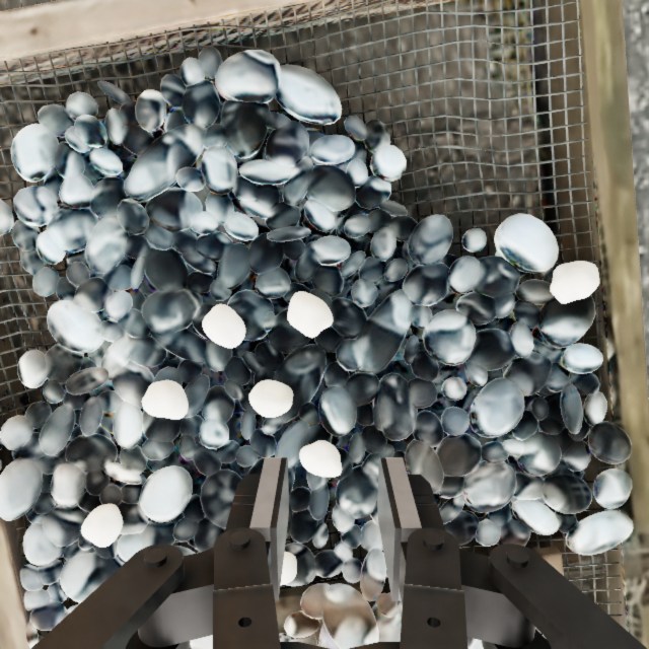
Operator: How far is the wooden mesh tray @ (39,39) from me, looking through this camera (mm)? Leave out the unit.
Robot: 315
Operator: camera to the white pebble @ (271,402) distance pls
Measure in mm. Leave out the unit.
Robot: 334
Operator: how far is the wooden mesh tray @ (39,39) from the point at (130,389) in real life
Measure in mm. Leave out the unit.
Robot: 185
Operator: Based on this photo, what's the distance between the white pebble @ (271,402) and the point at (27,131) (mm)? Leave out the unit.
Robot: 186
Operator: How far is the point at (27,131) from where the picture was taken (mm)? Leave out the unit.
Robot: 322
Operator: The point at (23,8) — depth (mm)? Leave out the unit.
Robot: 312
